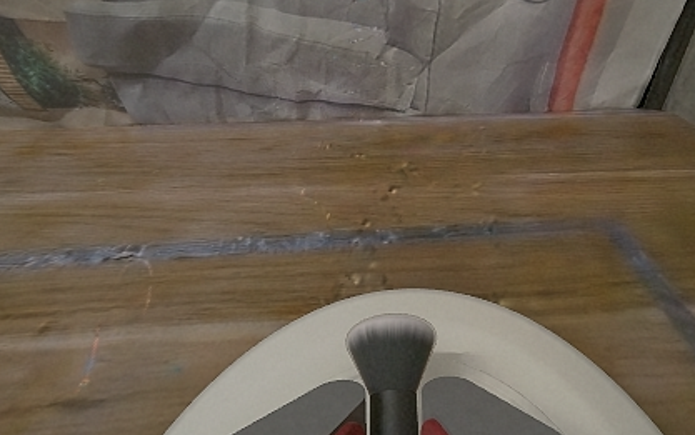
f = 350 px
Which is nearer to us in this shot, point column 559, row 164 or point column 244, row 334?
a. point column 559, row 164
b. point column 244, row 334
b
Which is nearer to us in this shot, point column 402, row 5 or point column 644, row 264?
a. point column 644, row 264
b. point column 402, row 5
a
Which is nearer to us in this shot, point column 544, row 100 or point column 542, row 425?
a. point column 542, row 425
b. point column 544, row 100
a
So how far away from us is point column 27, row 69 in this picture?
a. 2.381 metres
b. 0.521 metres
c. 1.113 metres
b
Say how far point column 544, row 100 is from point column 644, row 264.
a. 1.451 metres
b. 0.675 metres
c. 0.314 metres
c
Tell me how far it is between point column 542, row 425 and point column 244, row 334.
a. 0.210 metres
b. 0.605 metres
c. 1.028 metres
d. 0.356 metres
a
